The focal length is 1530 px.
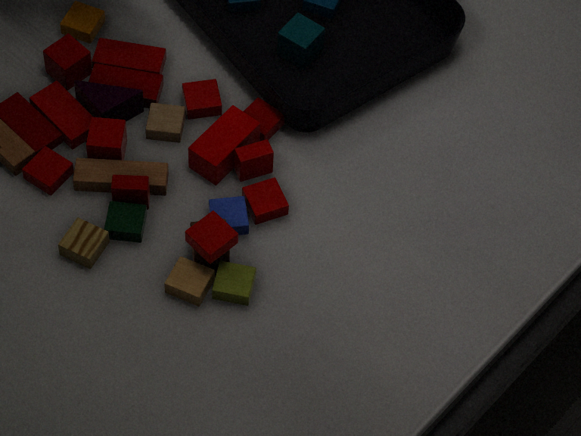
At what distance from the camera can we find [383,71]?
1.326m

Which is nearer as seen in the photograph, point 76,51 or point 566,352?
point 76,51

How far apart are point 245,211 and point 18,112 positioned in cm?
21.3

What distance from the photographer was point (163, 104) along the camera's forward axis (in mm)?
1282

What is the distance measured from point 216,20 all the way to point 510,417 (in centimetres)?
83.3

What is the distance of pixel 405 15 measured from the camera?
1362mm

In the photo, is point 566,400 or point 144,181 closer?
point 144,181

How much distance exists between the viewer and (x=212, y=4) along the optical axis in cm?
136.1

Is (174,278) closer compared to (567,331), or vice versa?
(174,278)

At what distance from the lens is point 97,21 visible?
132.9 centimetres

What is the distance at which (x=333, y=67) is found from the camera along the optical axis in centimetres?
132.6

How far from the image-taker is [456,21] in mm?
1332

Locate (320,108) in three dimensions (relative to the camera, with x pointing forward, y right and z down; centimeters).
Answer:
(125.4, 2.5, -9.0)

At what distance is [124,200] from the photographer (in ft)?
4.026

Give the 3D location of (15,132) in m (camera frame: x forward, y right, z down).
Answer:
(1.262, -0.227, -0.071)

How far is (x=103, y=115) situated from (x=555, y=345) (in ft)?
3.151

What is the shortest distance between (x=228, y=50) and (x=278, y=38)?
0.045m
